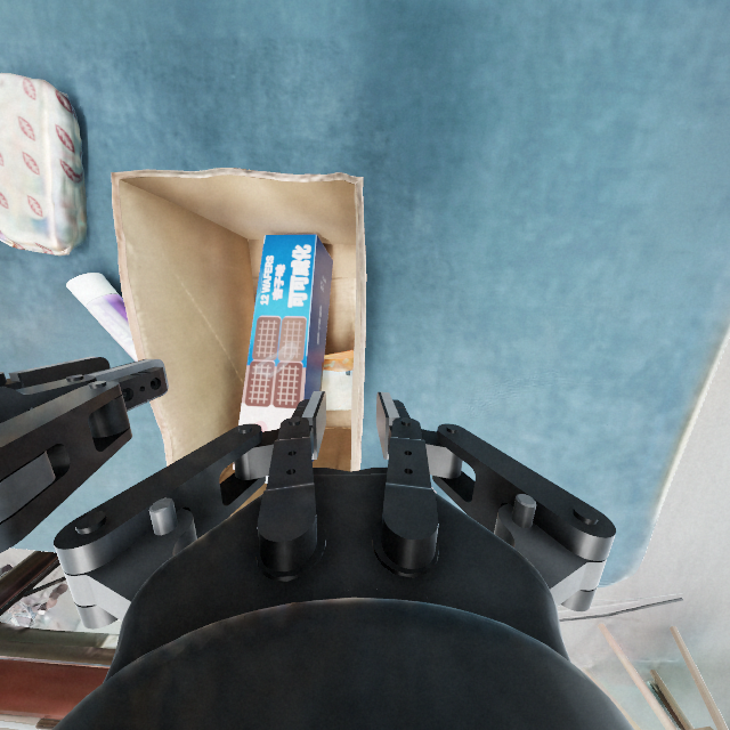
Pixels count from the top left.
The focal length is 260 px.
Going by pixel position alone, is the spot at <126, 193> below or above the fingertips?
Above
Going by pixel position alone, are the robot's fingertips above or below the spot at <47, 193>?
Below
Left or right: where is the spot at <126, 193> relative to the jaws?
Left
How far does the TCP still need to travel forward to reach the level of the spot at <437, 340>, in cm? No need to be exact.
~16 cm
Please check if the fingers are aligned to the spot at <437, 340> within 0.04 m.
No
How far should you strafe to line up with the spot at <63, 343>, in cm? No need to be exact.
Left by 36 cm
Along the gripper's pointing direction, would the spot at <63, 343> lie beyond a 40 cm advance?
No
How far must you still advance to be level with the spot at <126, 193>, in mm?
~26 mm
